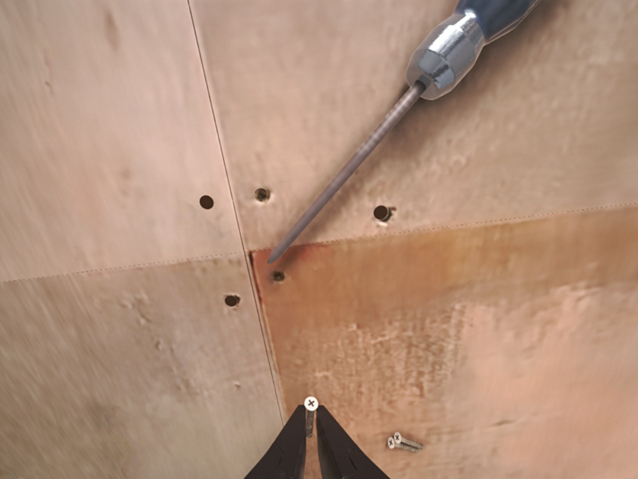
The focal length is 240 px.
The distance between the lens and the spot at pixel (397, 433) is 18.8 centimetres.
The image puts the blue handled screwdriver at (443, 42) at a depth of 9.3 centimetres.
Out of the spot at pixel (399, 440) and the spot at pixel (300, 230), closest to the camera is the spot at pixel (300, 230).
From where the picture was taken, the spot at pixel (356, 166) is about 11.2 centimetres away.
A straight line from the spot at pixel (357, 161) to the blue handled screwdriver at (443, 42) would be 5.1 centimetres long.
